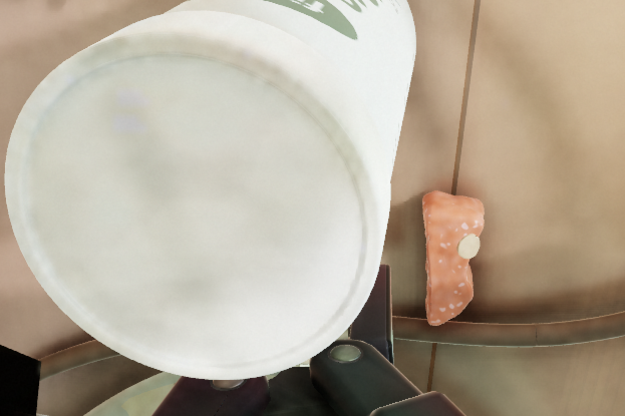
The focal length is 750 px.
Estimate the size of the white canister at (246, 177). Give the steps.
True size ≈ 5.5 cm
Opposite edges: (39, 282), (407, 97)
Size in pixels = √((407 − 39)² + (282 − 97)²) = 412 px
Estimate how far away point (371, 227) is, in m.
0.080
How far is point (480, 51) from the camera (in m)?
0.161
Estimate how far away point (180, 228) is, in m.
0.082
